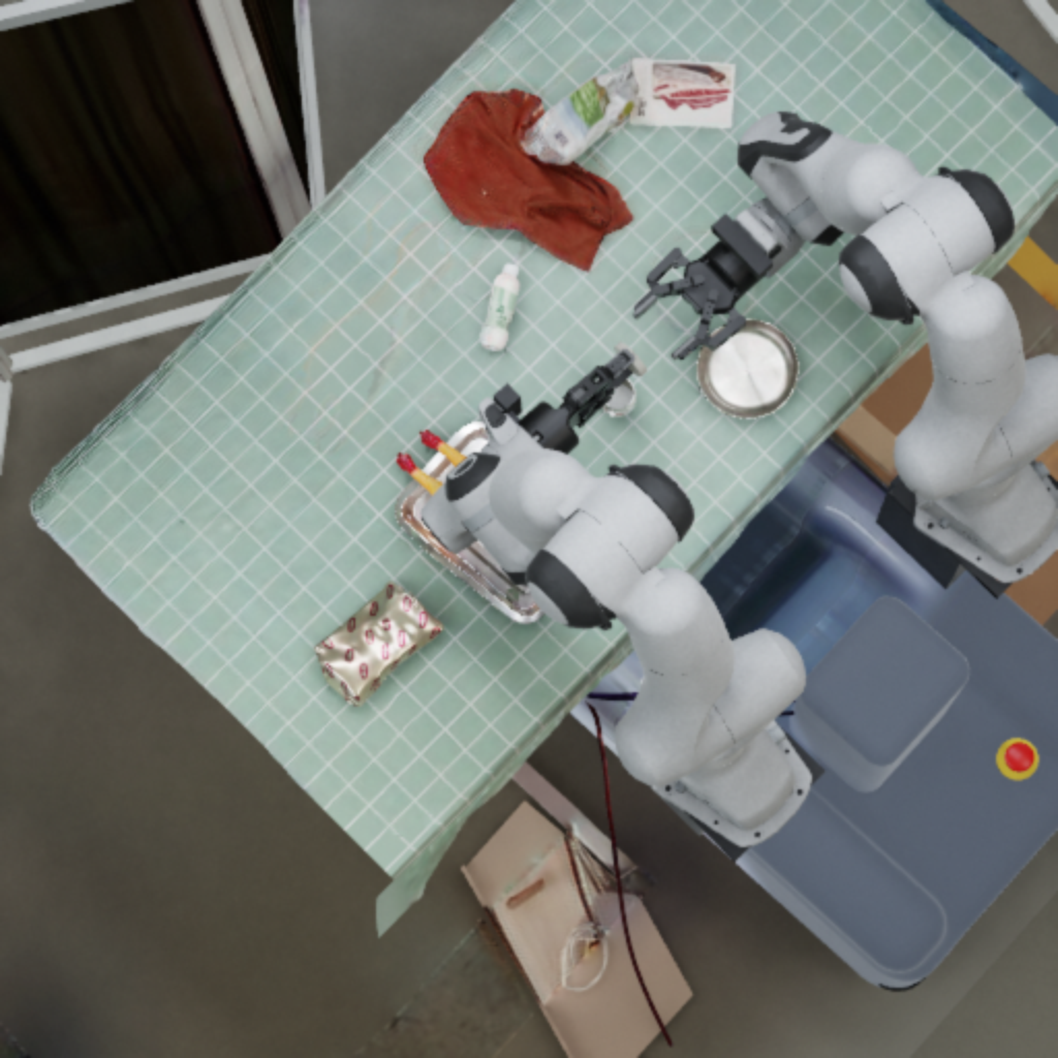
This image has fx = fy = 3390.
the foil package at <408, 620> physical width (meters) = 0.1
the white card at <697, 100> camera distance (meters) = 4.7
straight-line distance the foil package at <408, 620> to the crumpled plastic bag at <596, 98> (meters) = 0.8
